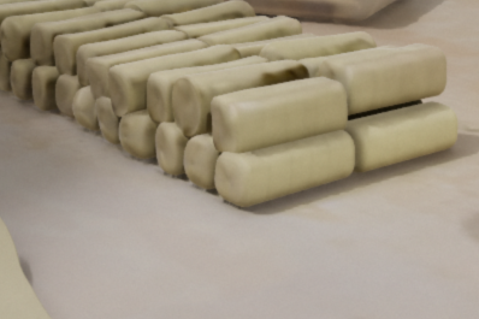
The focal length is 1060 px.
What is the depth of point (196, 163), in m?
0.460
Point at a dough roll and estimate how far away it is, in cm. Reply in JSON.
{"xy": [246, 113], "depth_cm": 44.2}
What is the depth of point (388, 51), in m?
0.509
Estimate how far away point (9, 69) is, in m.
0.602
